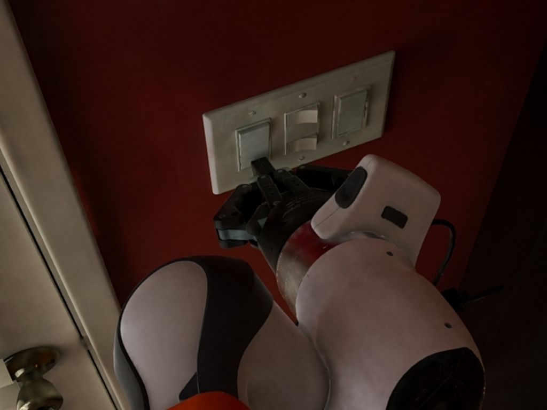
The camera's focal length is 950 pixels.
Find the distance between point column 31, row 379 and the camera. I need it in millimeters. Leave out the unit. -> 991
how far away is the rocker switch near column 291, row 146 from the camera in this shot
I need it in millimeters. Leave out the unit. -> 847
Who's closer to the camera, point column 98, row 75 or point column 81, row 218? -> point column 98, row 75
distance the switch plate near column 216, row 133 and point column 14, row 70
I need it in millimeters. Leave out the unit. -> 208
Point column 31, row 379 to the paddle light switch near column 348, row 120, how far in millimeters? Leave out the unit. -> 436
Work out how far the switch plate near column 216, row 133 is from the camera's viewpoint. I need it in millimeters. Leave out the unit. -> 787
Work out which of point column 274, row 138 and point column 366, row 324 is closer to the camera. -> point column 366, row 324
